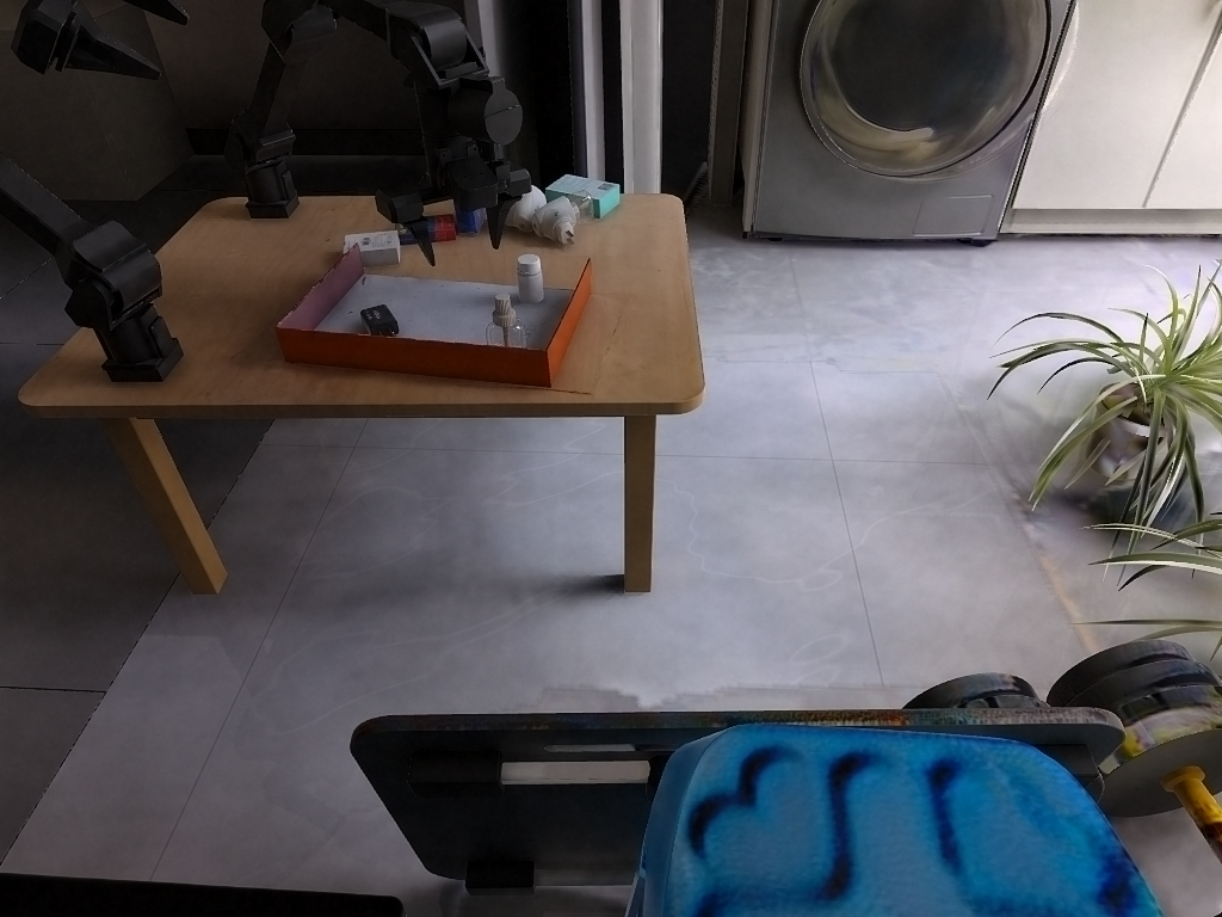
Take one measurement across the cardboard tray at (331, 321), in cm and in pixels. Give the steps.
Physical span ≈ 35.4 cm
Edges: (296, 304), (577, 323)
Span in pixels = sqrt((577 - 296)^2 + (323 - 304)^2) = 282 px
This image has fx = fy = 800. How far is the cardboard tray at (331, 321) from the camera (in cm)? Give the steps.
Distance = focal length * physical span / span in pixels = 800 * 35.4 / 282 = 100.4 cm
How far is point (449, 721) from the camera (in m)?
0.60
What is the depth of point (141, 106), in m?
2.34
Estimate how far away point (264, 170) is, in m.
1.25
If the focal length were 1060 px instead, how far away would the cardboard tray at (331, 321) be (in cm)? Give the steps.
Distance = focal length * physical span / span in pixels = 1060 * 35.4 / 282 = 133.1 cm
